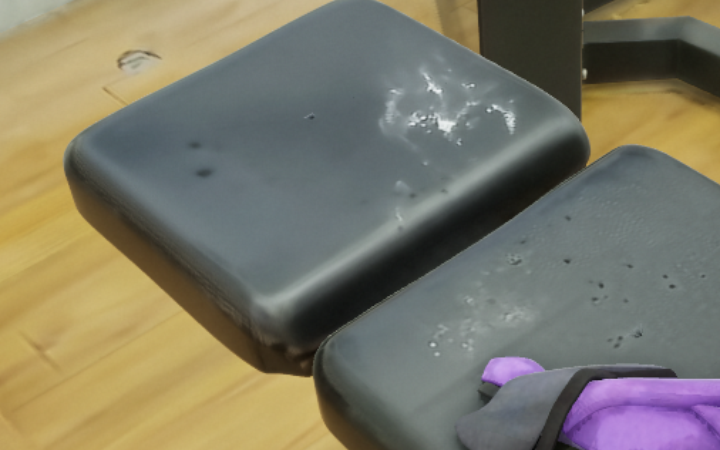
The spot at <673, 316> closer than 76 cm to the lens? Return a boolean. true
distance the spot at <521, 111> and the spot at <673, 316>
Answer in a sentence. Taking depth into account, the spot at <521, 111> and the spot at <673, 316> are 17.2 cm apart.
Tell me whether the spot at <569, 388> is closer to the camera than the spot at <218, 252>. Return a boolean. true
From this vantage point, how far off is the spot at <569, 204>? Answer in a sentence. The camera sees the spot at <569, 204> at a depth of 62.3 cm.
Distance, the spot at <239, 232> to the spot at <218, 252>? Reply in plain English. Straight-line distance, the spot at <239, 232> to the spot at <218, 252>: 1.7 cm.
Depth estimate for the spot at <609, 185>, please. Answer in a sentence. The spot at <609, 185> lies at roughly 63.0 cm from the camera.
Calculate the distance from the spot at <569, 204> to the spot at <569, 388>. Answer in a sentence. As the crow flies, the spot at <569, 204> to the spot at <569, 388> is 14.6 cm.
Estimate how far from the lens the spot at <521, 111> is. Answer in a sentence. The distance from the camera to the spot at <521, 111> comes out to 68.6 cm.
